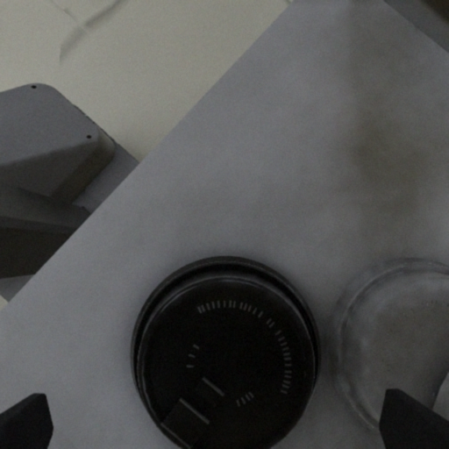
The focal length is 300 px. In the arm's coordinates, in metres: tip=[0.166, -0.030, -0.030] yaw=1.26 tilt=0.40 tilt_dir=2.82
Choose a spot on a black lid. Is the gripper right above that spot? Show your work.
Black lid: at (247, 375)
Spot straight below the gripper: (216, 359)
Offset right in the picture ≈ 0.012 m
Offset up in the picture ≈ -0.006 m
Picture right, in the arm's axes = (cos(yaw), sin(yaw)) = (cos(1.26), sin(1.26)) = (0.306, 0.952)
Picture up, in the arm's axes = (-sin(yaw), cos(yaw)) = (-0.952, 0.306)
Move = offset right × picture right + offset up × picture up = 0.012 × (0.306, 0.952) + (-0.006) × (-0.952, 0.306) = (0.009, 0.010) m
Goal = tip + move = (0.166, -0.030) + (0.009, 0.010) = (0.175, -0.020) m
Length of the move = √(0.009² + 0.010²) = 0.013 m
Lined up (within 0.02 m)? 0.013 < 0.02, so yes
